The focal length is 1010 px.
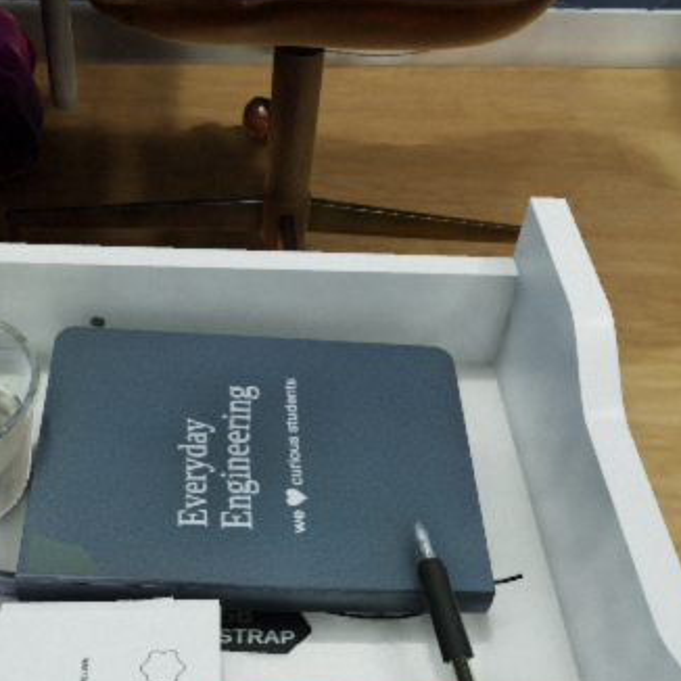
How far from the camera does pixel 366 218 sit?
1235 mm

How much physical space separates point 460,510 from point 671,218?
3.980 ft

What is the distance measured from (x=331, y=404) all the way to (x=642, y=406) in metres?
0.863

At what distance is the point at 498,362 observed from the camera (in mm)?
499

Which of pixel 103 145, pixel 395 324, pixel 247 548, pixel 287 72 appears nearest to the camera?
pixel 247 548

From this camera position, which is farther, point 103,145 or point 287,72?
point 103,145

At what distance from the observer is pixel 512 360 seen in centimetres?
47.6

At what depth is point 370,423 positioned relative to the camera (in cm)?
43.1

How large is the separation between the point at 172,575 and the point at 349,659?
7.6 cm

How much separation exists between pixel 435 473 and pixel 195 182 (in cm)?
110.0

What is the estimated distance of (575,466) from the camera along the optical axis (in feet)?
1.295

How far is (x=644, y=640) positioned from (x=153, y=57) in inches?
59.37

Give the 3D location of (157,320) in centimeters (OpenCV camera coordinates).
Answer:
(-8.5, -0.9, 46.5)

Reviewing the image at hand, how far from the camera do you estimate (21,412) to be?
1.214 feet

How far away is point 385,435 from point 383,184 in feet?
3.616

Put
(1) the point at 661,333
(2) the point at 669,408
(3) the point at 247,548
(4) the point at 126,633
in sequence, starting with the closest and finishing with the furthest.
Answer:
(4) the point at 126,633 → (3) the point at 247,548 → (2) the point at 669,408 → (1) the point at 661,333

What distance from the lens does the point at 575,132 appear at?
65.23 inches

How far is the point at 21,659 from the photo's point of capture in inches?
12.92

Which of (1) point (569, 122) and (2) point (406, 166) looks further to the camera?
(1) point (569, 122)

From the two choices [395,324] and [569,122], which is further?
[569,122]

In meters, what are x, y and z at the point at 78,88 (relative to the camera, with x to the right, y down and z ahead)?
(-0.414, -0.396, 1.601)

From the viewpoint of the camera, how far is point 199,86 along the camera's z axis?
1.642 meters

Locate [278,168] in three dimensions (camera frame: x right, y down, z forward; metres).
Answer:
(-0.070, -0.195, 1.156)
